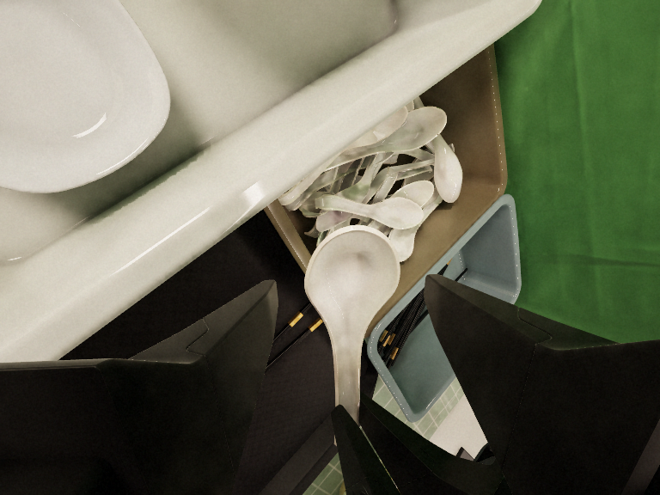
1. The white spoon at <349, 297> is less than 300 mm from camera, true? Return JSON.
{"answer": true}
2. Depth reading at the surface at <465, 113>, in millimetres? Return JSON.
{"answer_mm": 367}
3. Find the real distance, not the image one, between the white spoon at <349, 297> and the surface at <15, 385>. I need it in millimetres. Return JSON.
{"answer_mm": 124}
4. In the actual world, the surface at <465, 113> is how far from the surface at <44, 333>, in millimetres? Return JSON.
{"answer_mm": 427}
